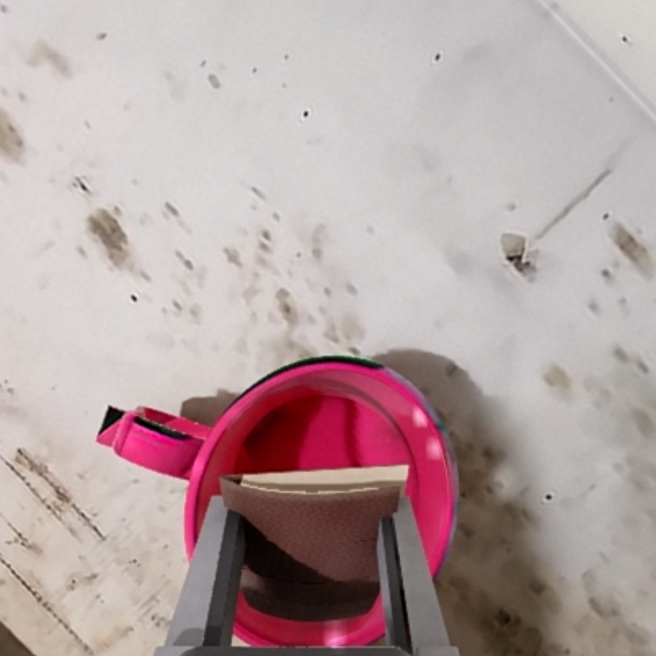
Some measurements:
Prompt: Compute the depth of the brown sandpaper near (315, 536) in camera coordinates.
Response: Approximately 5.5 in

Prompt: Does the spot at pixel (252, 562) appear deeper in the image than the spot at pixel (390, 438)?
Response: No

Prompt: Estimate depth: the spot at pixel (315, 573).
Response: Approximately 5.9 in

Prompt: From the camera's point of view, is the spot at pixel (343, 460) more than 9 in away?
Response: Yes

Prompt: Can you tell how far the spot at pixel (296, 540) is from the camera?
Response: Approximately 5.6 in

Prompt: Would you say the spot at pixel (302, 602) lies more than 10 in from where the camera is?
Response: No

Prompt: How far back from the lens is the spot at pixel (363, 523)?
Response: Approximately 5.5 in

